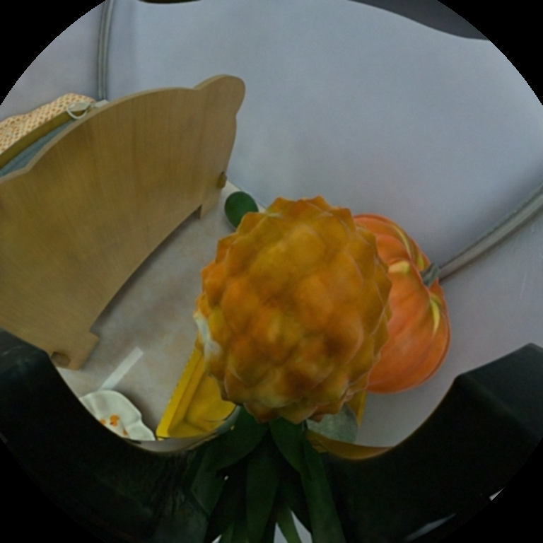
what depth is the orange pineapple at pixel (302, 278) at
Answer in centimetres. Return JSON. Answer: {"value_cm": 6.7}
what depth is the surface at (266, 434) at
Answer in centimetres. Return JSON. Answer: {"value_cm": 7.3}
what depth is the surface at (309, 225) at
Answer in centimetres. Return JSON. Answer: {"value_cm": 7.8}
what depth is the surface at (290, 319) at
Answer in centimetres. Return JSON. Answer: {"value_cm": 6.5}
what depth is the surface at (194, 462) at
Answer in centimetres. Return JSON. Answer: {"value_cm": 4.6}
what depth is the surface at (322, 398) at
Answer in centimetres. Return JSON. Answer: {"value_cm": 6.6}
